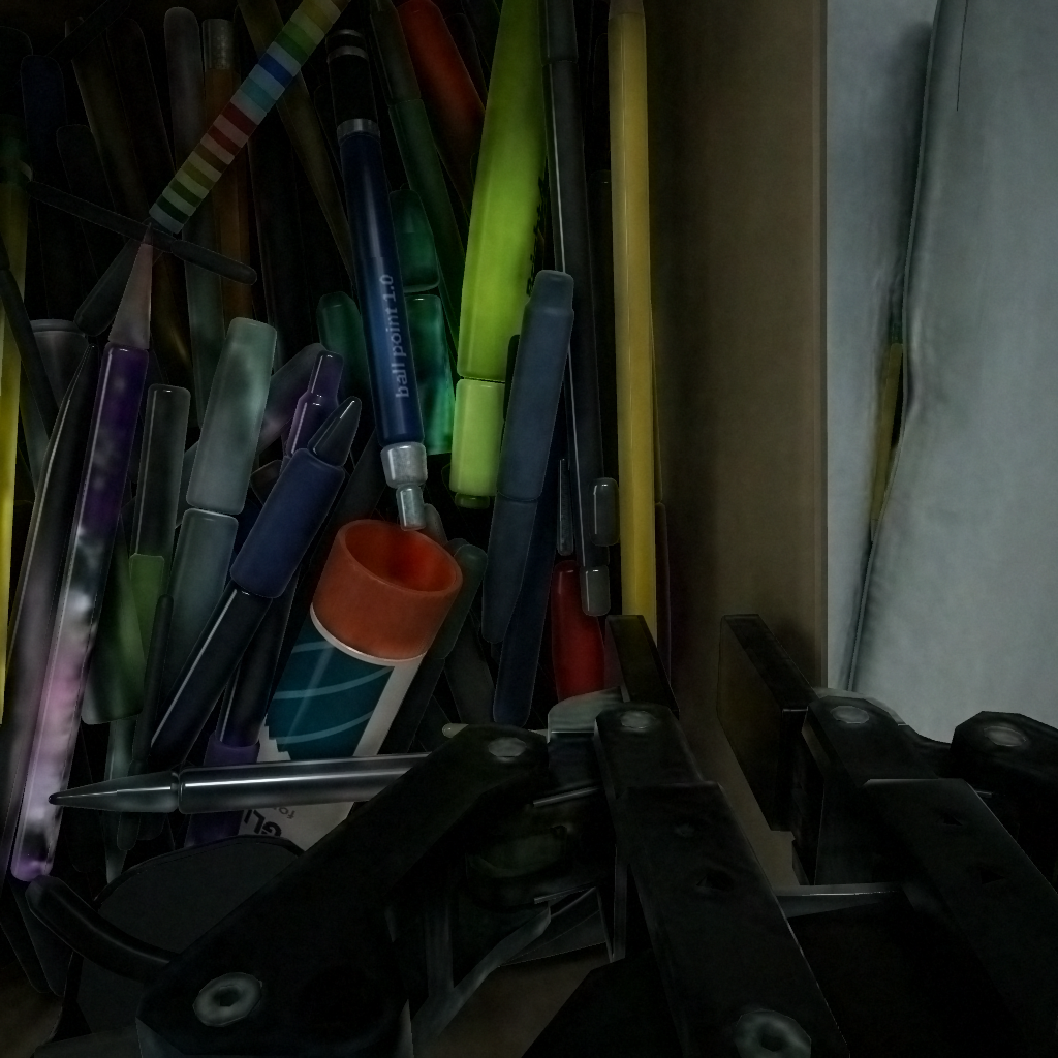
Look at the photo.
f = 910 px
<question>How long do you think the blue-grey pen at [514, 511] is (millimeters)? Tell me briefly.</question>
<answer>The length of the blue-grey pen at [514, 511] is about 81 mm.</answer>
